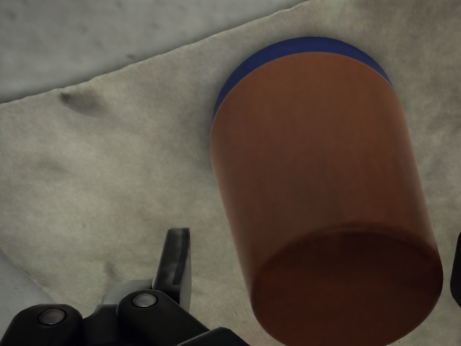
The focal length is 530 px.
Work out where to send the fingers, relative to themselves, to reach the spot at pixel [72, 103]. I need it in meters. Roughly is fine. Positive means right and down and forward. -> -0.09, -0.03, +0.06
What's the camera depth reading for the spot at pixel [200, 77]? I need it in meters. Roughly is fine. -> 0.21
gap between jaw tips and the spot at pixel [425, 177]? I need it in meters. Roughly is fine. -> 0.10
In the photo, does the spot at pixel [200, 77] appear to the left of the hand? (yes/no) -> Yes
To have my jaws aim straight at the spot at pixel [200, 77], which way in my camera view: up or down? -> up
